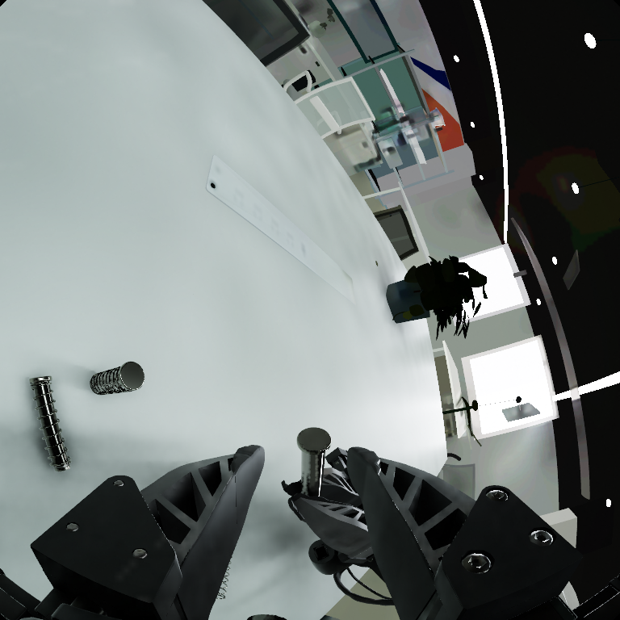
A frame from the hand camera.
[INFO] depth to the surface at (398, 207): 127.6 centimetres.
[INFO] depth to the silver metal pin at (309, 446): 12.6 centimetres.
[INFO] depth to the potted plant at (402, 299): 96.9 centimetres.
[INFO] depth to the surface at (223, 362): 28.6 centimetres.
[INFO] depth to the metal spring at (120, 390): 14.3 centimetres.
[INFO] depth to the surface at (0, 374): 10.6 centimetres.
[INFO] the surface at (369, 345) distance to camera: 70.0 centimetres.
